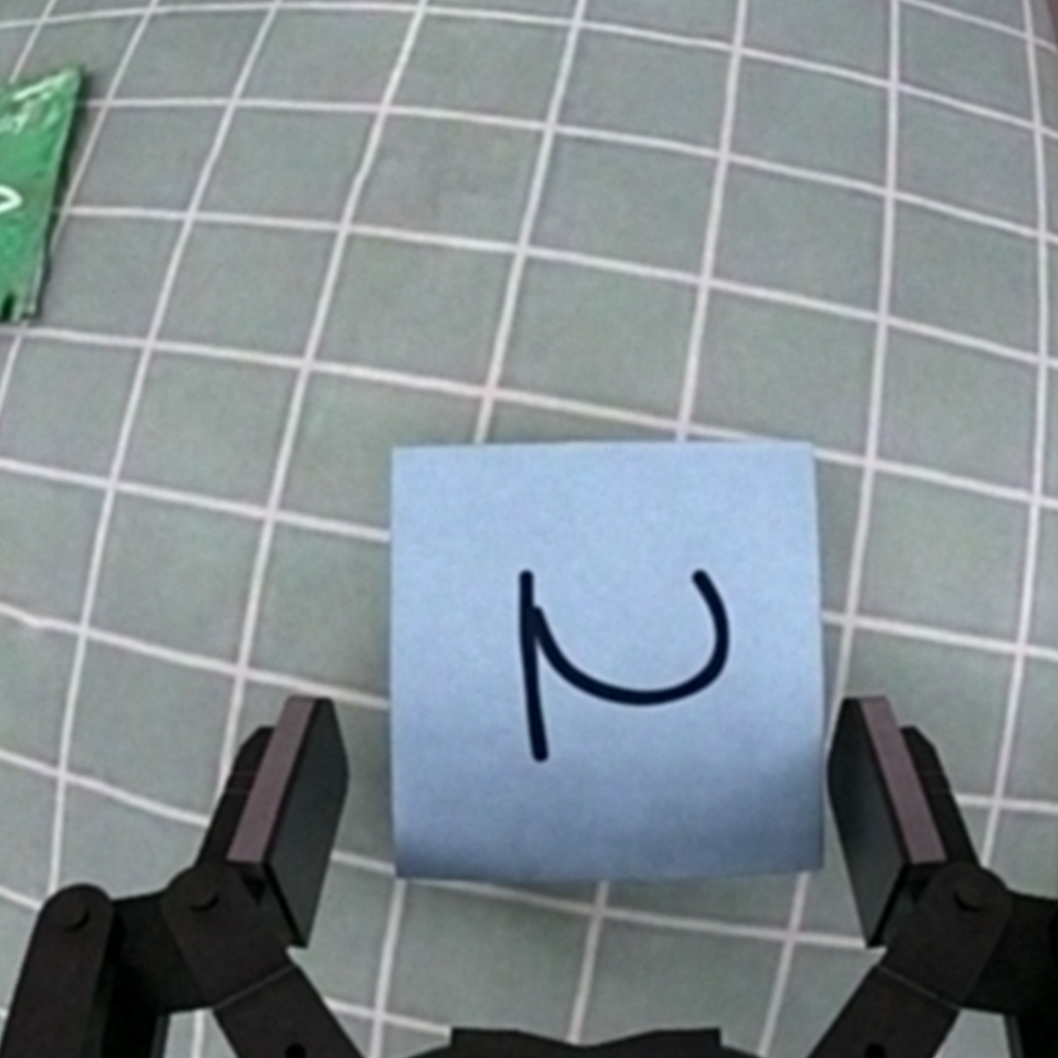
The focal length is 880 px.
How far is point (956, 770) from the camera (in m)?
0.20
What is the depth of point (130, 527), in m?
0.20
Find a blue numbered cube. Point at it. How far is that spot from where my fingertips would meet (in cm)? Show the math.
Where the fingertips would meet: at (587, 715), depth ≈ 15.1 cm
Blue numbered cube: at (659, 704), depth ≈ 13.4 cm
Ahead = object depth − fingertip depth = 13.4 − 15.1 = -1.7 cm
Right of the fingertips ≈ 1.1 cm
Down from the fingertips ≈ -0.5 cm
Distance = √(ahead² + right² + down²) = √((-1.7)² + 1.1² + (-0.5)²) = 2.1 cm
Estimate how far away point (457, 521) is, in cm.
13.8
